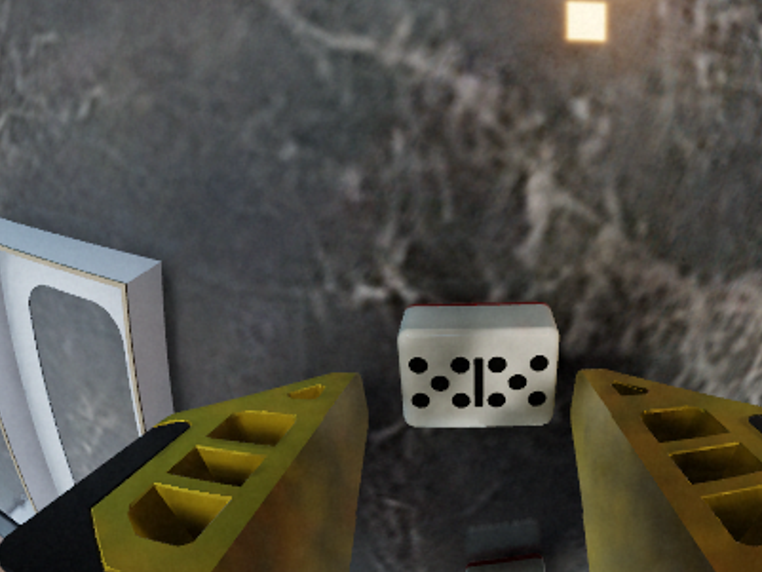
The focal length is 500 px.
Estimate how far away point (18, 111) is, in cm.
9.2
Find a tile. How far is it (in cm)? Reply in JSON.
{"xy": [460, 384], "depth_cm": 8.9}
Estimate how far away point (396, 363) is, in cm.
10.4
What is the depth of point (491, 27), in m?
0.086
